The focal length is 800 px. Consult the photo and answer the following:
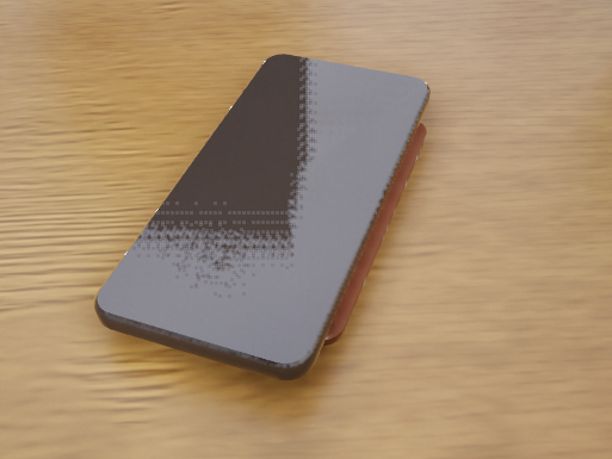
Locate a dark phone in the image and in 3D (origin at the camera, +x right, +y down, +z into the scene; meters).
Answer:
(313, 165), at (0.003, -0.024, 0.295)

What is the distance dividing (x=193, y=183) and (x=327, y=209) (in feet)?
0.17

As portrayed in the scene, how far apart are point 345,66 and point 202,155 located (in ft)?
0.26

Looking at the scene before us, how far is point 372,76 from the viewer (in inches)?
13.17

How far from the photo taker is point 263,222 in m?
0.28

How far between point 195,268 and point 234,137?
6.9 cm

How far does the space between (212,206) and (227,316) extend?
0.05 meters

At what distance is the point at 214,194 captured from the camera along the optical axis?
0.936 feet

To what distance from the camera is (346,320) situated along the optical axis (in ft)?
0.84

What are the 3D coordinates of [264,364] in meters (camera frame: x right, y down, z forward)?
(-0.012, 0.039, 0.234)

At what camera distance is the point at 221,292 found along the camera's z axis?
0.829 feet

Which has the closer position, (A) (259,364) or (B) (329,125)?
(A) (259,364)

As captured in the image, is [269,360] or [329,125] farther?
[329,125]

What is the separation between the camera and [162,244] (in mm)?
268

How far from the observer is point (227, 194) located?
0.936 ft

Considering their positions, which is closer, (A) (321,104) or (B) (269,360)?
(B) (269,360)

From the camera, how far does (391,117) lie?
315 mm

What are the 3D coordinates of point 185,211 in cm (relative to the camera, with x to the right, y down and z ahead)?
(-4.2, -0.6, 28.0)
